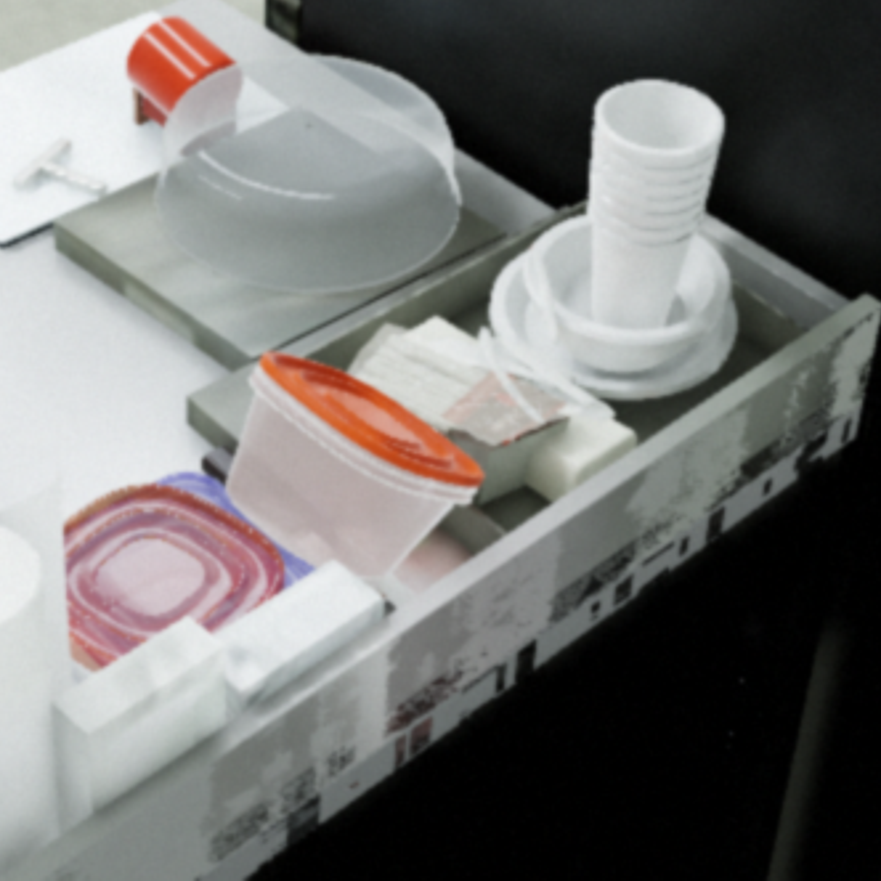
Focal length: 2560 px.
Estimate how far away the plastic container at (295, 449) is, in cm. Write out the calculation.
Physical size ≈ 14.0 cm
Edge pixels: (239, 440), (418, 541)
Size in the image = sqrt((418 - 239)^2 + (541 - 440)^2) = 206 px
Depth = focal length * physical size / size in the image = 2560 * 14.0 / 206 = 174.0 cm
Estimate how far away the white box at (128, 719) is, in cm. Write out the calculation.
Physical size ≈ 11.9 cm
Edge pixels: (56, 768), (225, 655)
Size in the image = sqrt((225 - 56)^2 + (768 - 655)^2) = 203 px
Depth = focal length * physical size / size in the image = 2560 * 11.9 / 203 = 150.1 cm
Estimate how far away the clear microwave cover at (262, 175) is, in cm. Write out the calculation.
Physical size ≈ 23.4 cm
Edge pixels: (159, 175), (453, 175)
Size in the image = 453 - 159 = 294 px
Depth = focal length * physical size / size in the image = 2560 * 23.4 / 294 = 203.8 cm
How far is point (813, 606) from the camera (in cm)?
218.5
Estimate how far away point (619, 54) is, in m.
2.052
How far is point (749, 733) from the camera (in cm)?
220.0
